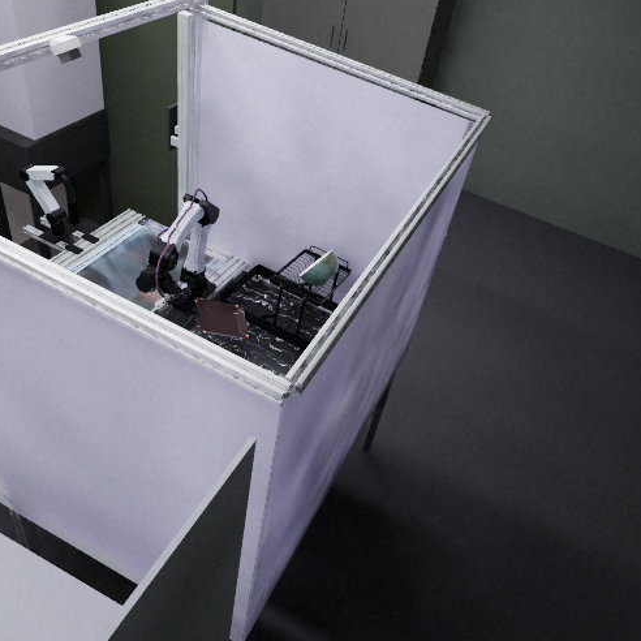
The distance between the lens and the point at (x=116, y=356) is 1.15 m.
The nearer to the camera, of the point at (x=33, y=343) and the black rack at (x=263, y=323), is the point at (x=33, y=343).
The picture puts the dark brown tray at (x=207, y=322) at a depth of 2.20 m.
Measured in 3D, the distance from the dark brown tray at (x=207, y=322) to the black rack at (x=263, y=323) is 0.24 m.
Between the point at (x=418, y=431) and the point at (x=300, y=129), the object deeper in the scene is the point at (x=418, y=431).
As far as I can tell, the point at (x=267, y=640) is 2.33 m from the camera.
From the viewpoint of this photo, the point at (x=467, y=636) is 2.43 m away.
